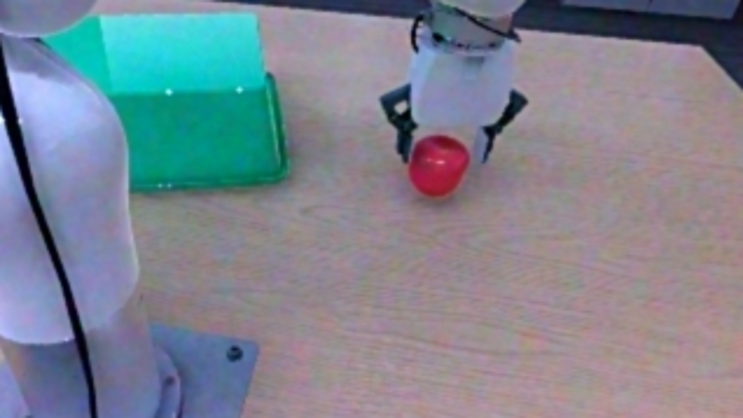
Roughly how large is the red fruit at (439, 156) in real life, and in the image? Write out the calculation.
Real span ≈ 7.8 cm
Endpoints: (427, 196), (447, 135)
Span in the image = sqrt((447 - 427)^2 + (196 - 135)^2) = 64 px
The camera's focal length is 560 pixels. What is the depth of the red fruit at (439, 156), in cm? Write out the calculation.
Distance from the camera = focal length * real span / span in the image = 560 * 7.8 / 64 = 68.2 cm
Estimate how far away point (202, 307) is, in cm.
55.9
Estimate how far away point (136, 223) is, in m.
0.655
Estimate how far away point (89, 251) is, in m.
0.313
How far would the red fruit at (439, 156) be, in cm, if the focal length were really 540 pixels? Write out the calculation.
Distance from the camera = focal length * real span / span in the image = 540 * 7.8 / 64 = 65.8 cm
